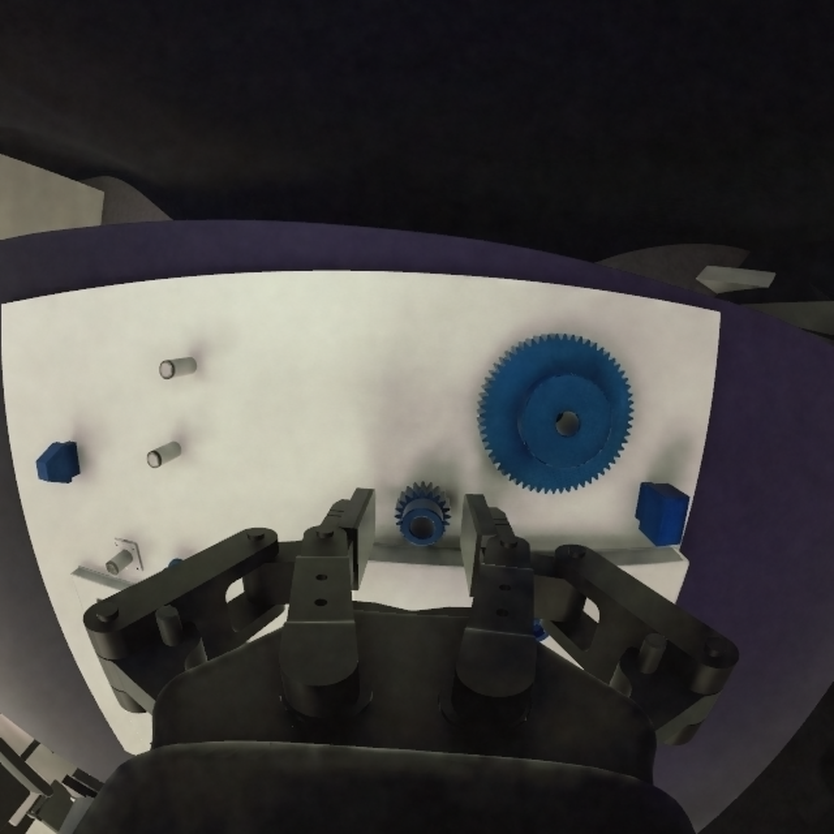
**Question:** how far left right up down to get on point (680,786)
I need it in centimetres. Leave out the unit. Use signs: + is right and up.
**Answer:** 24.6, -31.7

**Question:** Tell me the horizontal and vertical moves to align the end effector with the small blue block @ (61,471). I need it in centimetres. Leave out the unit. Positive means right and up.
**Answer:** -18.1, 0.9

**Question:** what correction lines the end effector up with point (568,302)? horizontal and vertical
I need it in centimetres. Leave out the unit. Count right and up as positive.
**Answer:** 5.8, 8.1

**Question:** Camera frame question: should the TCP go up or down to point at point (71,373)?
**Answer:** up

**Question:** Tell me the sideways distance I'd have to cover to line up with point (71,373). I need it in centimetres. Leave out the unit. Count right as positive.
**Answer:** -17.9

**Question:** What depth would a depth sensor at the camera report for point (680,786) (centimetres)? Leave out the unit.
**Answer:** 22.9

**Question:** Find the distance between the small blue block @ (61,471) and the camera. I need it in centimetres. Leave out the unit.
**Answer:** 16.0

